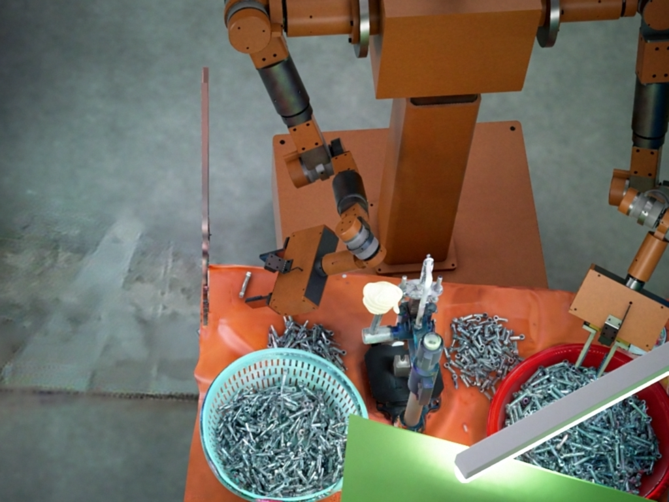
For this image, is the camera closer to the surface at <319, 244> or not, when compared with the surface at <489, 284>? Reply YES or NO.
YES
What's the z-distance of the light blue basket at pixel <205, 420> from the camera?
3.3m
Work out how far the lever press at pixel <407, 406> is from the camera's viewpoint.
3.3m
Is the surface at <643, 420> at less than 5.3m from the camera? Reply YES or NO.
YES
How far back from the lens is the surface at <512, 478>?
2.6m
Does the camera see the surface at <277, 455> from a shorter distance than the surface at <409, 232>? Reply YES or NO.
YES
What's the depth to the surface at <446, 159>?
3.6m
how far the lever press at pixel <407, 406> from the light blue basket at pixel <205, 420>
0.4m
